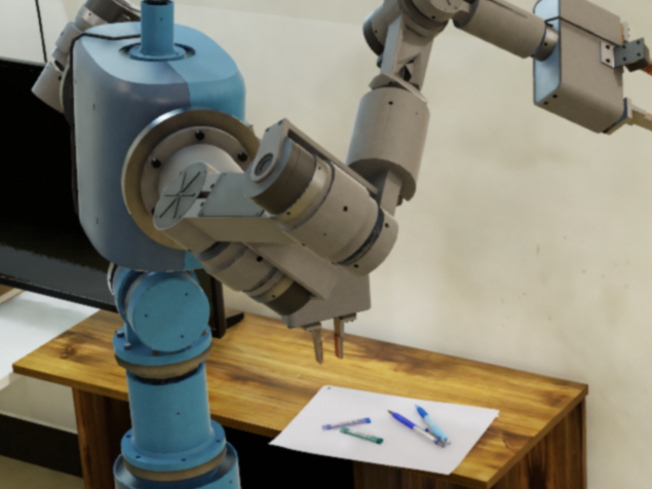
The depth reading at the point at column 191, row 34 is 2.37 m.
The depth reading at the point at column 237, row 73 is 2.21 m.
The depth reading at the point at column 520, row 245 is 3.02 m.
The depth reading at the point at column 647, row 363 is 2.97 m.
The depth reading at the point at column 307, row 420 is 2.98 m.
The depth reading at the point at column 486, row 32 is 1.94 m.
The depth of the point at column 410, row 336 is 3.21 m.
